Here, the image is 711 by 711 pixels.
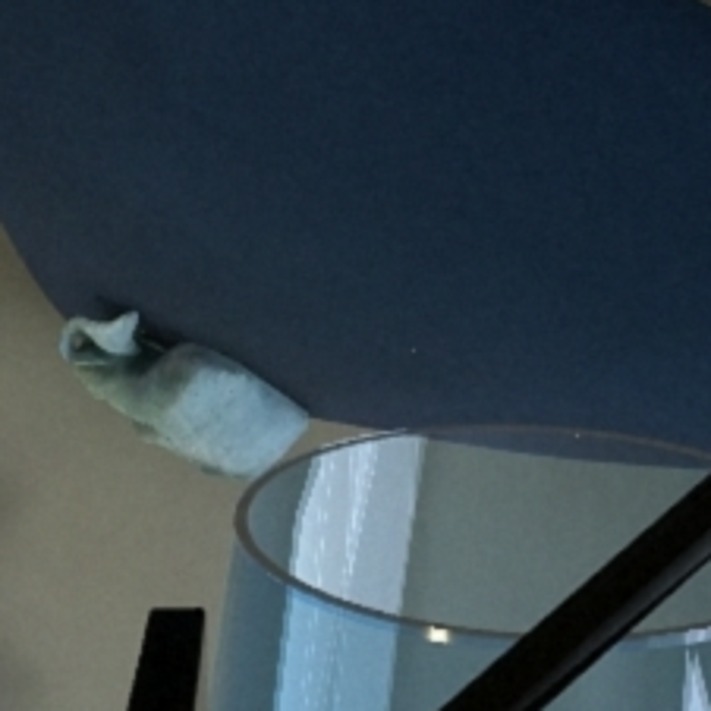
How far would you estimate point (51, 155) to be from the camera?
0.468 m

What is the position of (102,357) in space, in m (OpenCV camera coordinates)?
(-0.148, 0.001, 0.719)

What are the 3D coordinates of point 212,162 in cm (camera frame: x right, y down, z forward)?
(-4.4, -5.9, 38.8)

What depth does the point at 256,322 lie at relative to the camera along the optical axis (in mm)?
577

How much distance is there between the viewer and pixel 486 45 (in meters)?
0.249

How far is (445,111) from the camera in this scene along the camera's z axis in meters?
0.283

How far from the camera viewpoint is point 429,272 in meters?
0.393

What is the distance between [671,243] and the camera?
0.965ft

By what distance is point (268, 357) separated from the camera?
2.108 ft

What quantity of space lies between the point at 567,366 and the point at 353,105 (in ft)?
0.495

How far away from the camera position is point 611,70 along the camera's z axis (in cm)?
23.7

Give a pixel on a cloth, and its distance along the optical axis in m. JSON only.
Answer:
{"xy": [133, 363], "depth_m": 0.711}
